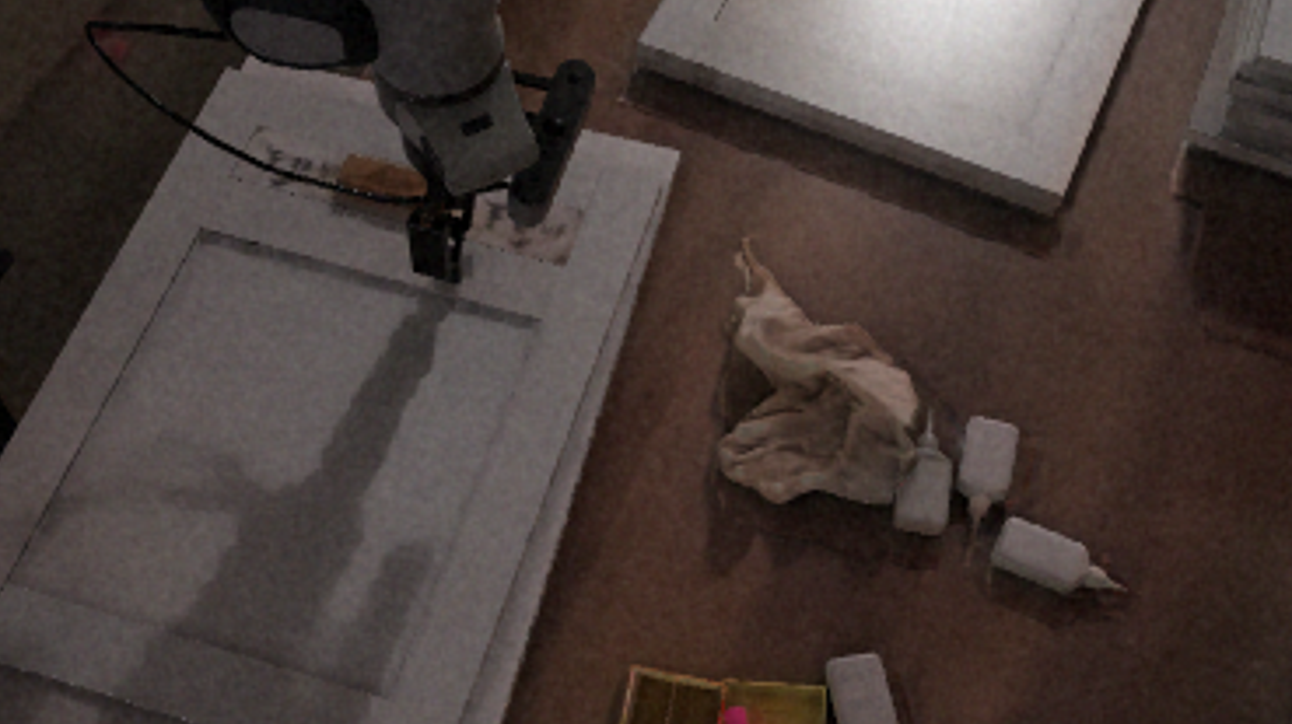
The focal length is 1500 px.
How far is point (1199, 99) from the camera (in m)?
1.29
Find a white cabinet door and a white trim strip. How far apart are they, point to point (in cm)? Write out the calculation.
White cabinet door: at (334, 466), depth ≈ 110.9 cm
White trim strip: at (169, 662), depth ≈ 102.8 cm
Offset across the image ≈ 16.7 cm
Depth offset = 110.9 - 102.8 = 8.1 cm
Distance = √(offset across the image² + depth offset²) = √(16.7² + 8.1²) = 18.6 cm
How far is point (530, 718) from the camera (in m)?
1.05
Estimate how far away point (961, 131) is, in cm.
127.3
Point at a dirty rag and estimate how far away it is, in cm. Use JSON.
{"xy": [793, 445], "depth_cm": 114.3}
